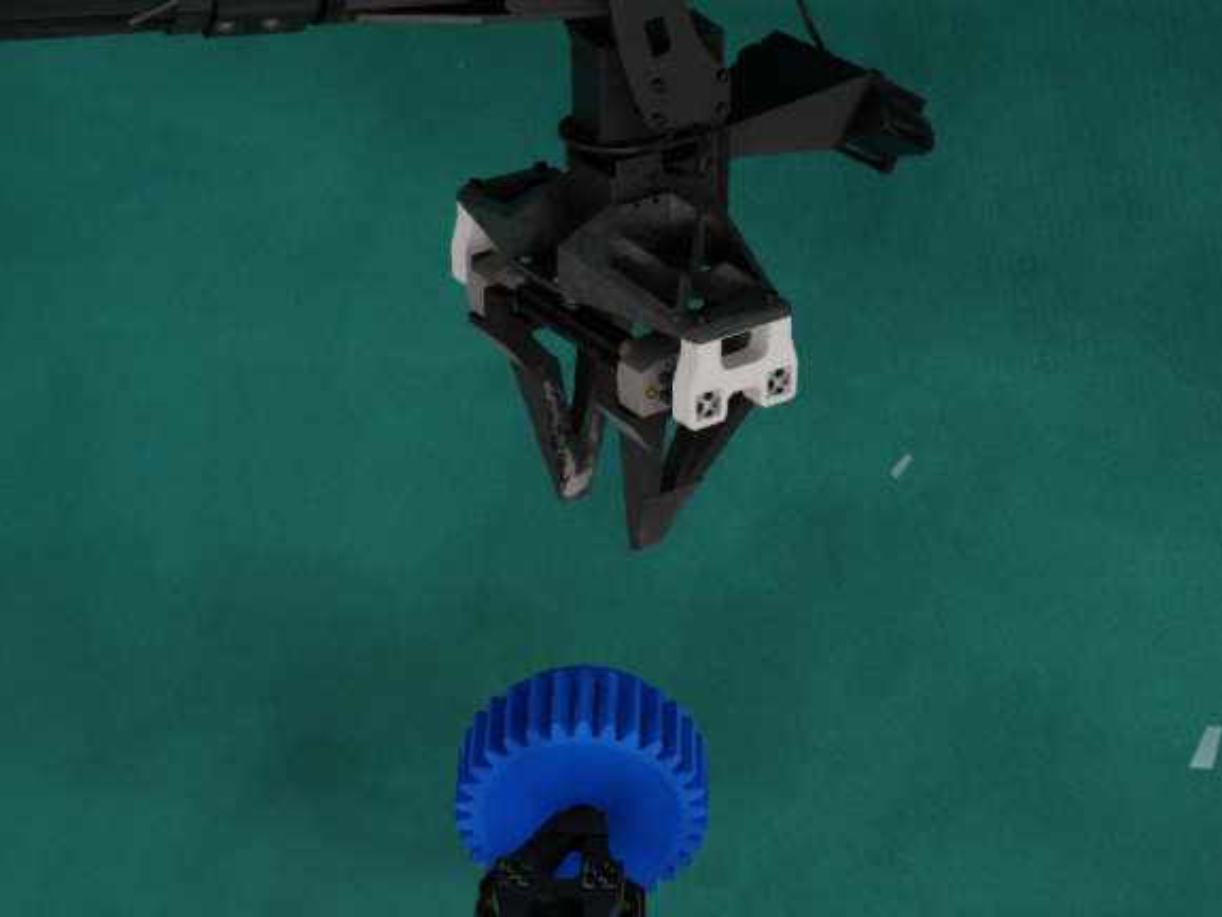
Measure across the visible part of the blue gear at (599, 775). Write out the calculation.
Actual size ≈ 9.7 cm
Endpoints: (458, 759), (708, 789)
Size in the image = √((708 − 458)² + (789 − 759)²) = 252 px
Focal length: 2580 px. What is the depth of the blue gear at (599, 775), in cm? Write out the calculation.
Distance = focal length × actual size / size in the image = 2580 × 9.7 / 252 = 99.3 cm
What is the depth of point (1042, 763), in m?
1.139
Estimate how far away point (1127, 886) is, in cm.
113.4
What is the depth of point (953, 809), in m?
1.136
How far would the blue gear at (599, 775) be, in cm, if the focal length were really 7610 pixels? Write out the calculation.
Distance = focal length × actual size / size in the image = 7610 × 9.7 / 252 = 292.9 cm
